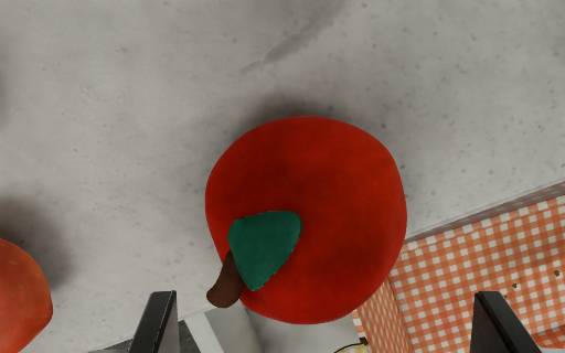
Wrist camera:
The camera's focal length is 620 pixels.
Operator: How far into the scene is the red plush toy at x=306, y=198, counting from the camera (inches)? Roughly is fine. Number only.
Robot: 8
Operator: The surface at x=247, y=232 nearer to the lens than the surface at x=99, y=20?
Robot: yes
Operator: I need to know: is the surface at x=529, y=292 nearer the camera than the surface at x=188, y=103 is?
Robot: no
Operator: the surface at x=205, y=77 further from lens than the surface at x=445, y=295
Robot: no
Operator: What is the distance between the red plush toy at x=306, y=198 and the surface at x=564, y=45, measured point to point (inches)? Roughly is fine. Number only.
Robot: 6
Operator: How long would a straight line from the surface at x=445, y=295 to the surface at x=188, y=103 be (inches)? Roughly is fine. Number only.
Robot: 11
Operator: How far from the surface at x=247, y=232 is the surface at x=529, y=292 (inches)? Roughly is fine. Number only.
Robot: 13
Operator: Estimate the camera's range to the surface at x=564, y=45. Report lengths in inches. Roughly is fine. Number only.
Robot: 10
